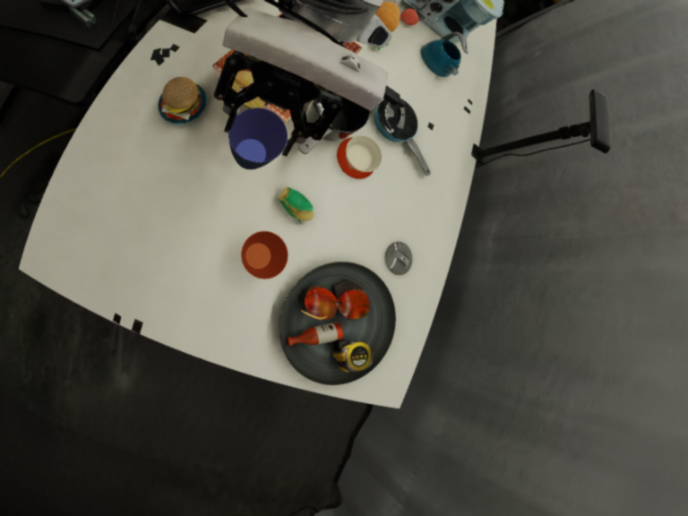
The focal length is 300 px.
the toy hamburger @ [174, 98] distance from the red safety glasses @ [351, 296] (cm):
50.6
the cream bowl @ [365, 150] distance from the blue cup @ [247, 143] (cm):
29.5
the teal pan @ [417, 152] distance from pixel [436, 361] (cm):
91.9
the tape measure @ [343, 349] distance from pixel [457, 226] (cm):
44.2
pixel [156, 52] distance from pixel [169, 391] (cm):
128.1
